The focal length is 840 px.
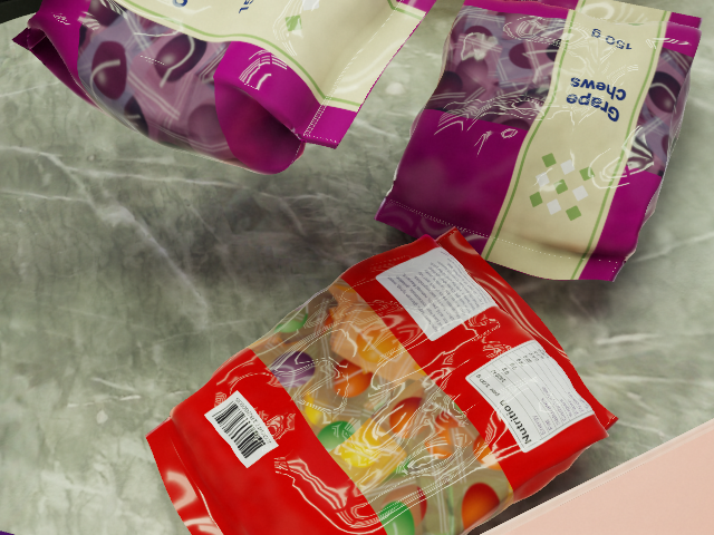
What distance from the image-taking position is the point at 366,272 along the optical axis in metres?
0.394

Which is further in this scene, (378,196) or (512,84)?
(378,196)

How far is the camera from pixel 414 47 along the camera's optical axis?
0.533 metres

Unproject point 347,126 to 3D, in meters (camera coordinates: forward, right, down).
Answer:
(0.276, -0.003, -0.046)

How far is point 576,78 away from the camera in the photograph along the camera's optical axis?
42.4 centimetres

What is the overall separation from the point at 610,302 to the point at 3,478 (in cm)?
32.6

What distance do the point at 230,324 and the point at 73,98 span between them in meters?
0.195

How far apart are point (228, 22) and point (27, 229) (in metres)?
0.248

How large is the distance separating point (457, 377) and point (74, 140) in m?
0.293

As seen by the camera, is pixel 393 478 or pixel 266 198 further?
pixel 266 198

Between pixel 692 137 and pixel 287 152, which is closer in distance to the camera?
pixel 287 152

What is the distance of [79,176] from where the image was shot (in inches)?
19.81

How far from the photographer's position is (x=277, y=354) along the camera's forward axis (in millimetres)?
384

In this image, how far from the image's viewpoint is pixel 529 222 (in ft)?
1.380

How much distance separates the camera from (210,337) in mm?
450

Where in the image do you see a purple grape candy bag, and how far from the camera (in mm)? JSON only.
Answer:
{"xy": [534, 85], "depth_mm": 427}

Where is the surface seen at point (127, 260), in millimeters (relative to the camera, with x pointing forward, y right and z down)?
(475, -130, -4)

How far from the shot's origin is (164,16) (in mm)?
310
